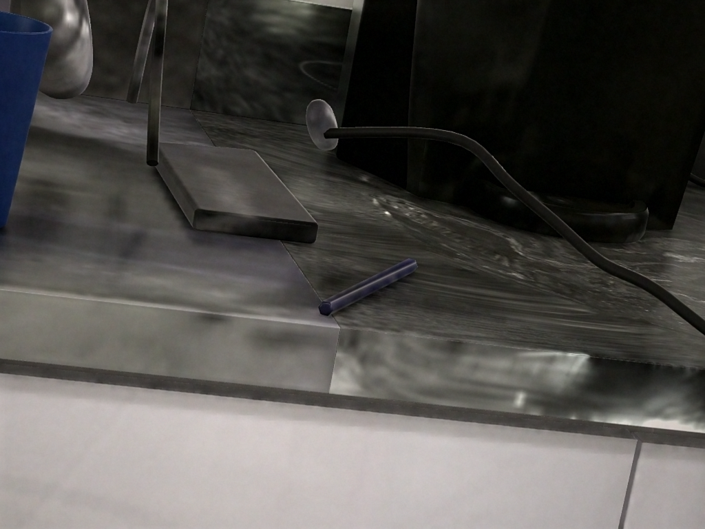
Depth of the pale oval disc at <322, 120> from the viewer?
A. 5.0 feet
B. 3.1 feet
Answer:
A.
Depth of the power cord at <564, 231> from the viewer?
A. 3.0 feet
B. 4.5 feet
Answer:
B.
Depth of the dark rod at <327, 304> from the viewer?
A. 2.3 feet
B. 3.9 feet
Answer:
B.
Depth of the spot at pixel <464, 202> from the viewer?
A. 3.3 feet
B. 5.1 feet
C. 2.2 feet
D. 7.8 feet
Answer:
B.
